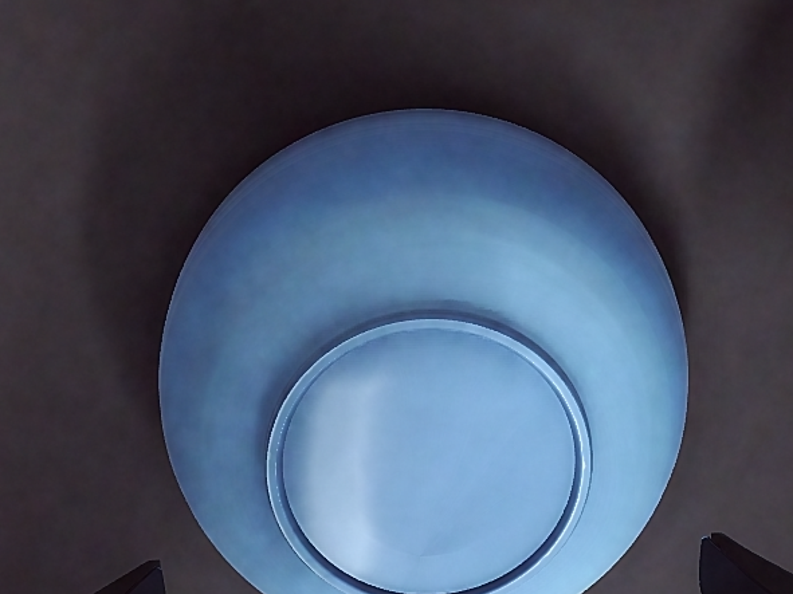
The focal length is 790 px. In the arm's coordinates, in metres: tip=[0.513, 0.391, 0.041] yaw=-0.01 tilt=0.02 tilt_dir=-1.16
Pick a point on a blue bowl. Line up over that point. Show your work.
Blue bowl: pixel (450, 361)
Where the gripper would land: (435, 470)
Gap right in the picture: about 0.003 m
Gap up in the picture: about 0.023 m
Picture right, in the arm's axes = (cos(yaw), sin(yaw)) = (cos(-0.01), sin(-0.01)) = (1.000, -0.010)
Picture up, in the arm's axes = (-sin(yaw), cos(yaw)) = (0.010, 1.000)
Move = gap right * picture right + gap up * picture up = 0.003 * (1.000, -0.010) + 0.023 * (0.010, 1.000) = (0.003, 0.023) m
New position = tip + move = (0.513, 0.391) + (0.003, 0.023) = (0.516, 0.414) m
Distance to move = sqrt(0.003^2 + 0.023^2) = 0.023 m
Lined up before moving (within 0.02 m)? 0.023 >= 0.02, so no
